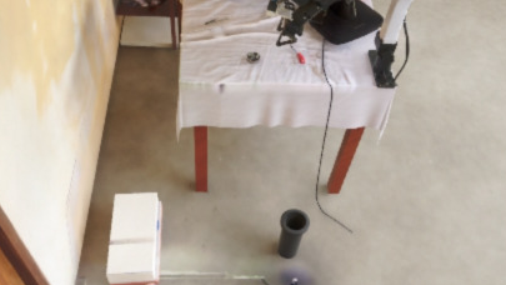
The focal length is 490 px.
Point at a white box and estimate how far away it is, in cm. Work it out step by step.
Location: (140, 256)
Endpoints: (130, 281), (134, 193)
Apparent size = sqrt((134 - 130)**2 + (281 - 193)**2) = 88 px
Real size ~ 38.6 cm
Depth = focal length * real size / apparent size = 490 * 38.6 / 88 = 214.9 cm
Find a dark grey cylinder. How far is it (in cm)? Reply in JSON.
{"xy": [299, 223], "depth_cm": 213.3}
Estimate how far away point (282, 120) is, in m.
1.949
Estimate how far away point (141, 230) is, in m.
2.067
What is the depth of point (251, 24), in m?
1.954
